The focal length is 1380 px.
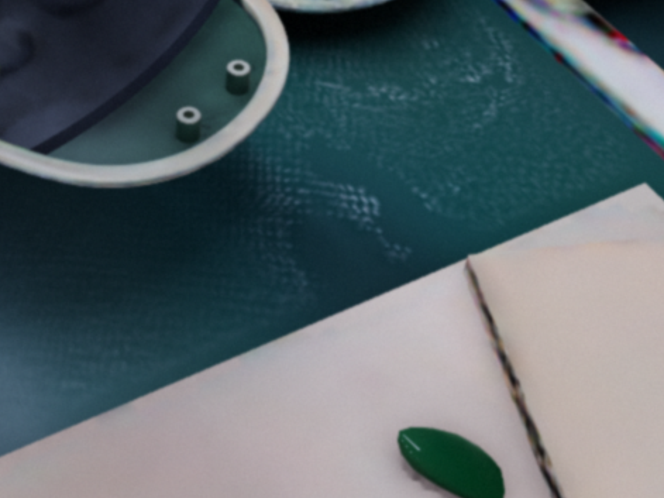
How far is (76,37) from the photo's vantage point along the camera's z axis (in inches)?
20.02

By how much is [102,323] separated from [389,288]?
0.12 meters

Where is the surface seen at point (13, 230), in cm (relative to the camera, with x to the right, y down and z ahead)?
(-12.8, -0.7, 54.7)

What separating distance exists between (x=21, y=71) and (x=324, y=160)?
153 millimetres

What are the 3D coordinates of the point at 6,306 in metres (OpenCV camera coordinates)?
(-0.125, 0.022, 0.521)

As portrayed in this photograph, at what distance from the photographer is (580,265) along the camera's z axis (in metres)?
0.55

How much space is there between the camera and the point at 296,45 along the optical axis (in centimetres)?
64.5

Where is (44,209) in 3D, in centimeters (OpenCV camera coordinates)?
(-11.8, -1.6, 55.7)

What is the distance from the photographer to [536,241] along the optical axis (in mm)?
577

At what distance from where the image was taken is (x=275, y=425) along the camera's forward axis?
0.50 metres

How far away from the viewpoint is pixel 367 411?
0.51 meters

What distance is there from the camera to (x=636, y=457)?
0.50m

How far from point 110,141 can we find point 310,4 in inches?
6.86

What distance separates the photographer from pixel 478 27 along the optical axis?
67.1 cm

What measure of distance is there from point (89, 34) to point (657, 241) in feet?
0.79

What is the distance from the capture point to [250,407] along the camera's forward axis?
50.3cm

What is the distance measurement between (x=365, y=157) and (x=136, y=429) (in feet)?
0.57
